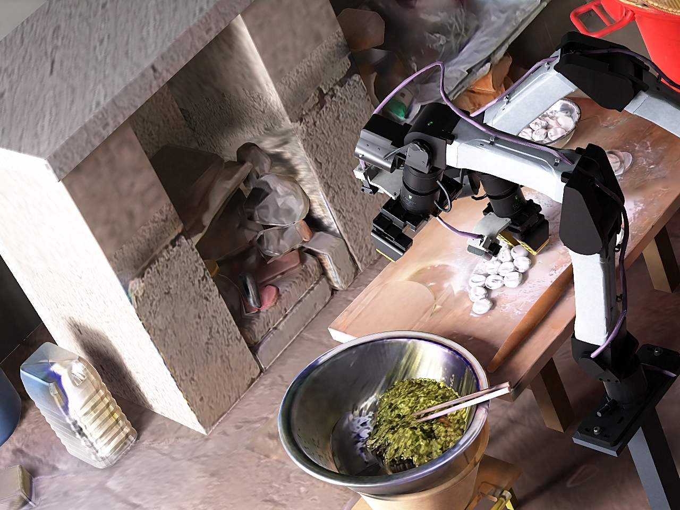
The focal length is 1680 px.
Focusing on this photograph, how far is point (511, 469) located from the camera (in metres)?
2.787

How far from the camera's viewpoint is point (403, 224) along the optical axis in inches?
97.29

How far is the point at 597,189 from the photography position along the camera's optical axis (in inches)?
91.76

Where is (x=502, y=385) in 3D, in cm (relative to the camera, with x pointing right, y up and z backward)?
(25.1, -20.1, -259.2)

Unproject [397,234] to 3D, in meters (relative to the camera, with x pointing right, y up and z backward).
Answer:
(0.084, 0.031, -2.480)

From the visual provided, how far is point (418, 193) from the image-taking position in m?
2.442

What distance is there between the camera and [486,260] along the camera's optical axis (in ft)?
9.417

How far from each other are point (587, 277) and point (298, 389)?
1.884ft

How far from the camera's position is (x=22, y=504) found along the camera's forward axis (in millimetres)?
3320

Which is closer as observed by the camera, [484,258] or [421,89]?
[484,258]

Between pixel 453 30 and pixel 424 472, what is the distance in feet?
4.473

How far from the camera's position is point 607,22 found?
10.037 feet

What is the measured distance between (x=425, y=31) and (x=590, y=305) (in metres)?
1.290

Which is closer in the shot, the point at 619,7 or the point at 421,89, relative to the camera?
the point at 619,7

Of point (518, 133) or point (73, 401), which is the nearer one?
point (518, 133)

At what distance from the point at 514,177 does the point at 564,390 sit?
2.373ft

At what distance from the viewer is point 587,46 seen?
8.798 feet
